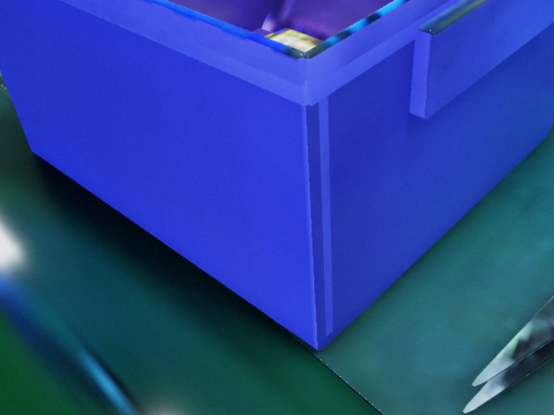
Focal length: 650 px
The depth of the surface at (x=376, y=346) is 12.6 cm.
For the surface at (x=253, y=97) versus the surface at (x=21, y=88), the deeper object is the surface at (x=21, y=88).
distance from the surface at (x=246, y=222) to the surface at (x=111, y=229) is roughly 5.3 cm
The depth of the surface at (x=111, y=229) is 15.8 cm.
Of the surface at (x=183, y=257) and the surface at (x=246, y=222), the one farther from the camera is the surface at (x=183, y=257).
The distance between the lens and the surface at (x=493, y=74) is 13.1 cm.
